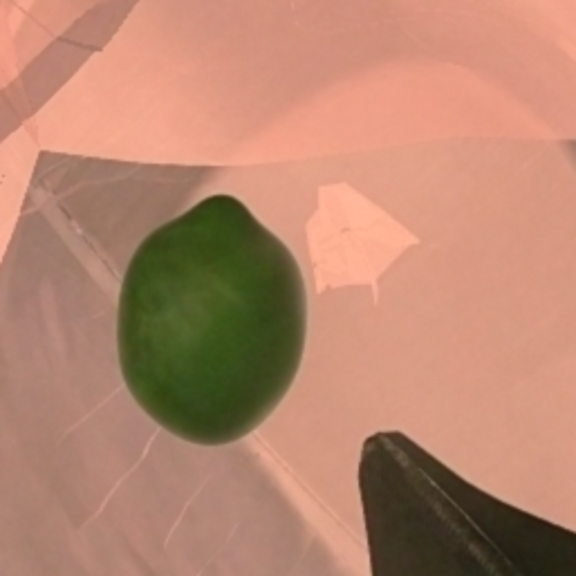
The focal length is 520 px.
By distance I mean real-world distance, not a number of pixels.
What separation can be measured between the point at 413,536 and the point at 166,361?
92 millimetres

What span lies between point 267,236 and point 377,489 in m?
0.095

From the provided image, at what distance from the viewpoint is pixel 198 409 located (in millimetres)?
156

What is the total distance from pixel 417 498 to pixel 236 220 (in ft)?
0.348

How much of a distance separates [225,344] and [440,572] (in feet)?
0.299

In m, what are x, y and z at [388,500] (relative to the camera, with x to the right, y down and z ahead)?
(0.021, 0.041, 0.093)

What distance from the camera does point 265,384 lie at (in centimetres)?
16.1

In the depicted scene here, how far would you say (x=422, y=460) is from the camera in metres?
0.092

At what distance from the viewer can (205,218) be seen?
0.160 meters

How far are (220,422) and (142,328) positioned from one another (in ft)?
0.128

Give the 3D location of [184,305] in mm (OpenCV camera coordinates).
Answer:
(-29, 5, 146)

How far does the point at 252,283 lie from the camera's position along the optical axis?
150mm

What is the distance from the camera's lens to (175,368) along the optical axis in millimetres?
151

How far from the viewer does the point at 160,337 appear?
5.88 inches

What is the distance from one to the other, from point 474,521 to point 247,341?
90 millimetres

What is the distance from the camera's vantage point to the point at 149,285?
15.1cm

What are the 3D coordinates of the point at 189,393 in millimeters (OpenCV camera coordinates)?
(-28, 32, 154)

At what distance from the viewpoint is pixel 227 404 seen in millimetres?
157
